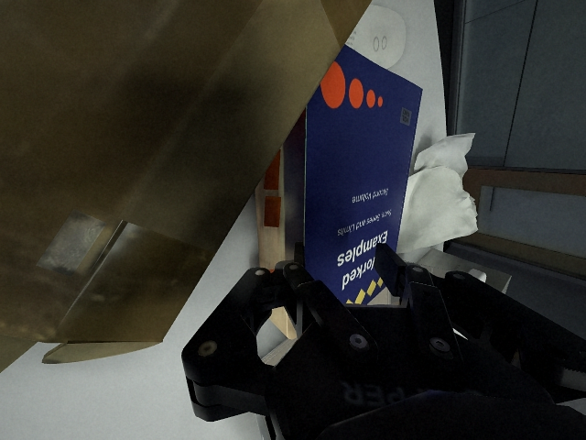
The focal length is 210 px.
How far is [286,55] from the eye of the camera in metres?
0.103

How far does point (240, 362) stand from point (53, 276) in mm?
76

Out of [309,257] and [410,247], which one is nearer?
[309,257]

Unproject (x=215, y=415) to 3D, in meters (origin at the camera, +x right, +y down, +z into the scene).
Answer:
(-0.026, 0.066, 0.071)

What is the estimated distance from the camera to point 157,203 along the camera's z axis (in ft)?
0.288

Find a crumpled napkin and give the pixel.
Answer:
(451,151)

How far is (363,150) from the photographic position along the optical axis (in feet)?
0.574

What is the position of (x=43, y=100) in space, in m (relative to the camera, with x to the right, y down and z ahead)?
(-0.082, -0.039, 0.069)

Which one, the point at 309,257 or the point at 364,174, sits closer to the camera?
the point at 309,257

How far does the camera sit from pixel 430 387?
6.0 centimetres

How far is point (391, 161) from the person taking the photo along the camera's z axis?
21.3 centimetres

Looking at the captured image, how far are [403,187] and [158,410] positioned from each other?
338mm

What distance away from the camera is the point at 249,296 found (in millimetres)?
95

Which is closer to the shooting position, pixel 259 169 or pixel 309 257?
pixel 259 169

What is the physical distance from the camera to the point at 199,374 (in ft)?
0.214

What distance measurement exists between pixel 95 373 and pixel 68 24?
8.34 inches

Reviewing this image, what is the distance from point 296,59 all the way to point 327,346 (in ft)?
0.428

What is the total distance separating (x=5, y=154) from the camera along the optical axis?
0.068 meters
